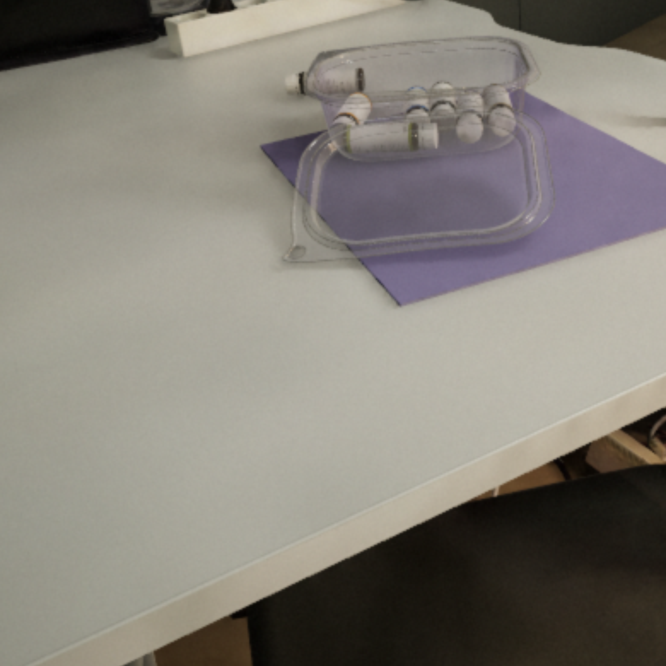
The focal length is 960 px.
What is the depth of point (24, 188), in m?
0.828
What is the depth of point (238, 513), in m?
0.442
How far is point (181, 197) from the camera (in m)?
0.778
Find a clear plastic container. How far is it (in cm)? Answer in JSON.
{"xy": [386, 154], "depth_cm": 71.8}
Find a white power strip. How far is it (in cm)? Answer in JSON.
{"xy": [342, 2], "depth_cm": 124.4}
